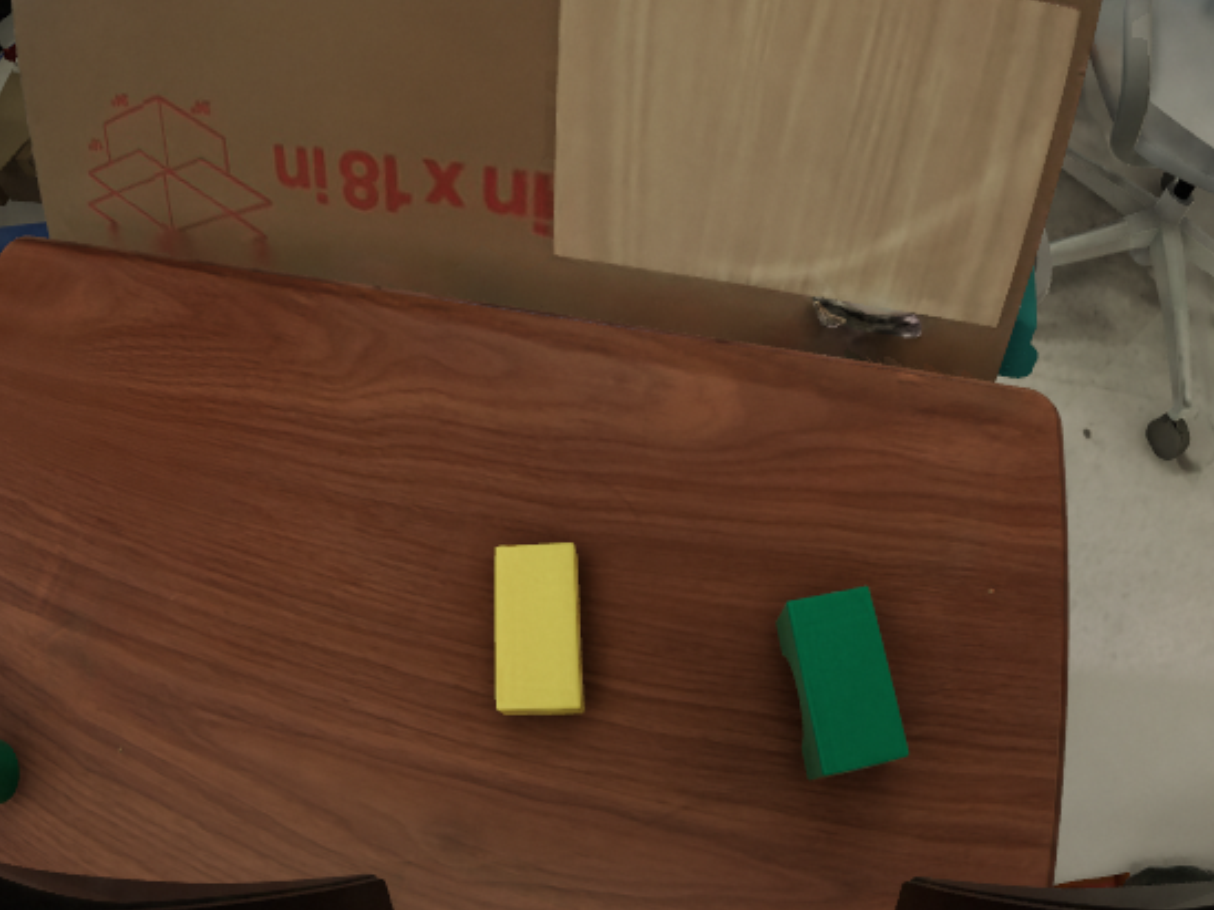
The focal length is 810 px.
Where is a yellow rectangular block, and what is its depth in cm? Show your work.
Pixel: (541, 656)
Opposite edges: (496, 628), (580, 628)
Size in pixels = 580 - 496 = 84 px
Actual size ~ 2.9 cm
Depth = focal length * actual size / size in pixels = 810 * 2.9 / 84 = 28.0 cm
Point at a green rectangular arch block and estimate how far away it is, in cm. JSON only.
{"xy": [838, 707], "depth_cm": 23.6}
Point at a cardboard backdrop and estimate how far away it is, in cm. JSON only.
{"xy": [289, 85], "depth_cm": 37.0}
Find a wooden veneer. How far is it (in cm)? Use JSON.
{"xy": [933, 193], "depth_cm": 33.4}
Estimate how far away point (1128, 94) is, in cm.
84.5
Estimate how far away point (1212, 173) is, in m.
0.868
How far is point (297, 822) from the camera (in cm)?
23.7
